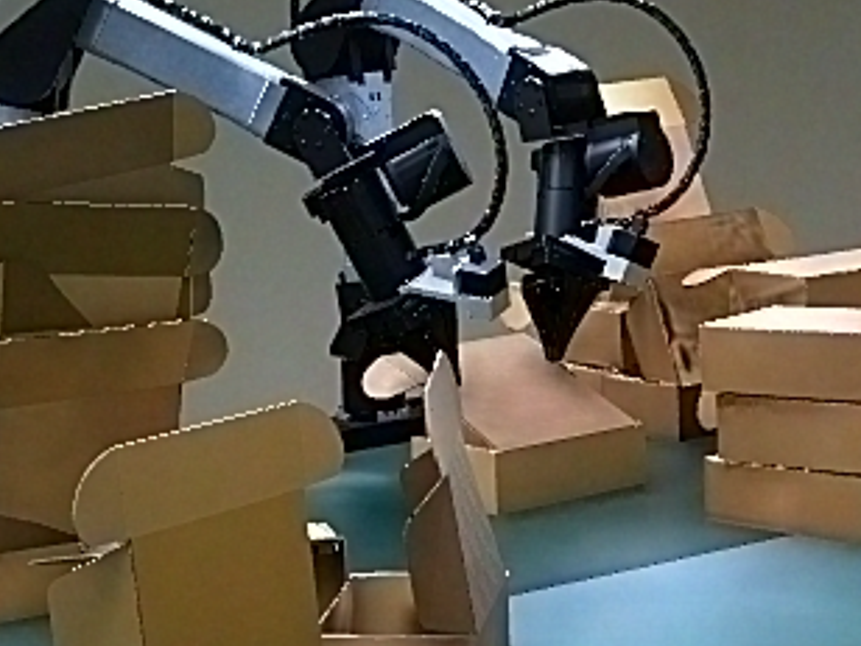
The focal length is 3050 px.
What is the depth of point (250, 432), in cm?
185.3
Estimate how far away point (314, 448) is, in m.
1.910
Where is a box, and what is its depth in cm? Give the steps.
Position in the image: (96, 247)
Edge pixels: (73, 304), (76, 204)
Span in pixels = √((76 - 73)² + (304 - 204)²) = 100 px
Real span ≈ 7.5 cm
Depth = focal length · real span / span in pixels = 3050 · 7.5 / 100 = 228.8 cm
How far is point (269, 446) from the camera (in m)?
1.870
